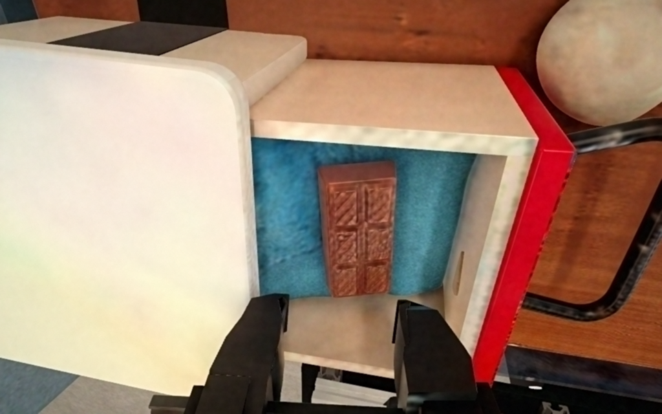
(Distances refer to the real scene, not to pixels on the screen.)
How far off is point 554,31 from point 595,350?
204 millimetres

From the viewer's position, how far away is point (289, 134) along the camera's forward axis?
11.9 centimetres

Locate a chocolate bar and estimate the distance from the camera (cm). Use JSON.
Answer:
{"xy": [353, 270], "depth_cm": 17.6}

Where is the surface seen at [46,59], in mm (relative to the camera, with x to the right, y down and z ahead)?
(-73, -38, 102)

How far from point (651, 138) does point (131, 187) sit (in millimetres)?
172

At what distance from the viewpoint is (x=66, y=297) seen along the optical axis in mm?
156

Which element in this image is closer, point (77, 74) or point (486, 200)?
point (77, 74)

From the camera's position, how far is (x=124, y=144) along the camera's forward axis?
11.2 centimetres

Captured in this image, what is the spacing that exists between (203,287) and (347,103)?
0.260 ft

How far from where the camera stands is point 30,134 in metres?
0.117

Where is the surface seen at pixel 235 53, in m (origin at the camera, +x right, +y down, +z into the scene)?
(-0.035, -0.057, 0.147)

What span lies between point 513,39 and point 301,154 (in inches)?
3.99

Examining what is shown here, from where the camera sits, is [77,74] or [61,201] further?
[61,201]

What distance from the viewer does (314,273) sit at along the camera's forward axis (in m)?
0.190

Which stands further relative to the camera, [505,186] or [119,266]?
[119,266]

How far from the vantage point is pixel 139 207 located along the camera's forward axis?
0.404ft

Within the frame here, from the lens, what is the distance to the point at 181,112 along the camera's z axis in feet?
0.337

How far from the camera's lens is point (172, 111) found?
103mm
